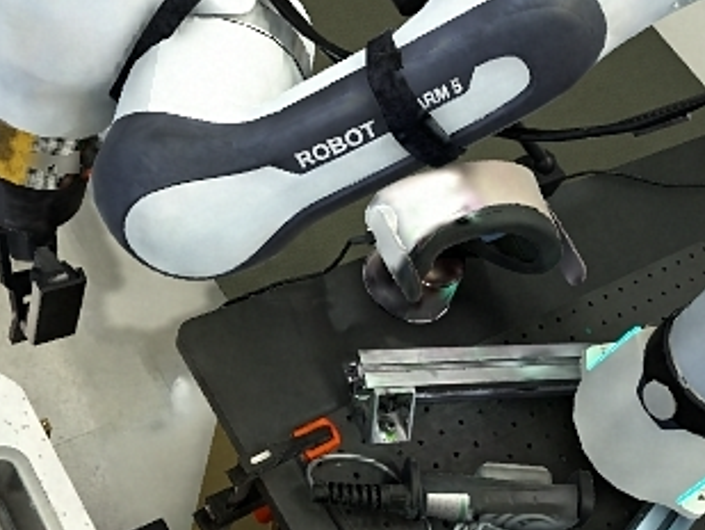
Estimate depth: the headset seen at <432, 222>. (in inches)

37.8 inches.

What is the distance between the camera and the dark grey cylindrical handle seen at <423, 496> (inches)?

36.6 inches.

How far back from the lens is the spot at pixel <468, 181> (inches)?

39.0 inches.

What distance is the spot at pixel <484, 67> from the camera at (inches)?

18.4 inches.

From the dark grey cylindrical handle seen at <423, 496>, how far is the headset seen at <432, 222> (inches)?

9.3 inches.

the spot at pixel <601, 165> further than 200 inches from cam
Return a boolean.

False

In three-dimensional space, how far apart are the spot at pixel <484, 67> and the spot at pixel <580, 291> (inches)?

29.6 inches.

